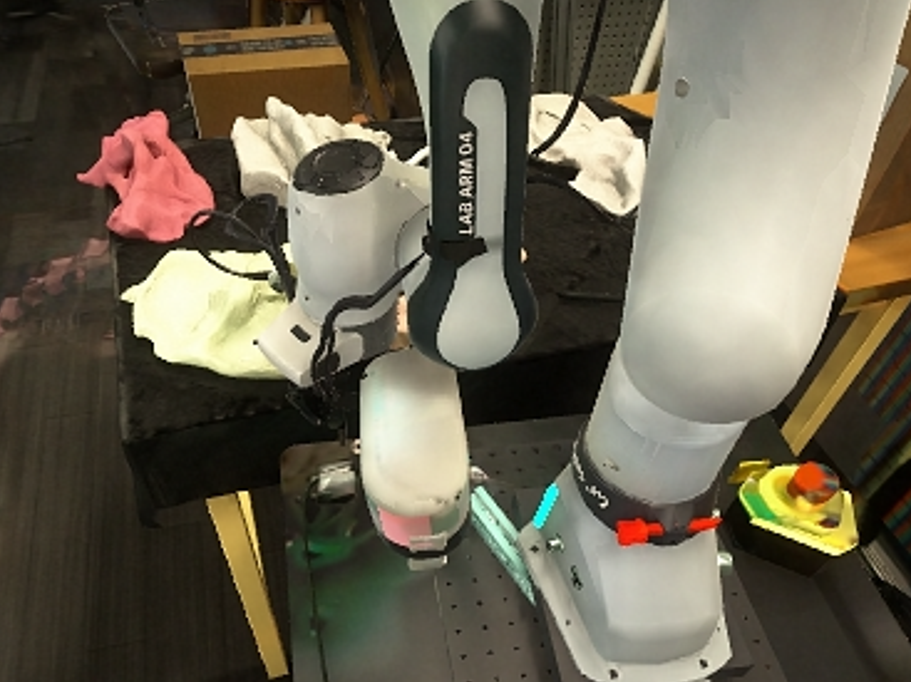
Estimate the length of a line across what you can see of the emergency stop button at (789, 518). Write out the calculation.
Physical span ≈ 11.0 cm
Endpoints: (789, 466), (789, 570)
Span in pixels = 570 - 466 = 104 px
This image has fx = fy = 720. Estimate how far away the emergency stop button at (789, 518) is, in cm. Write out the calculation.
Depth = focal length * physical span / span in pixels = 720 * 11.0 / 104 = 76.2 cm
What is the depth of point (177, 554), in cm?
167.4
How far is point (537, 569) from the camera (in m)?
0.670
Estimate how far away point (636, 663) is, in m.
0.614
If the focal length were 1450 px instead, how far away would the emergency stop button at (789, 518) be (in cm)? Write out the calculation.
Depth = focal length * physical span / span in pixels = 1450 * 11.0 / 104 = 153.4 cm
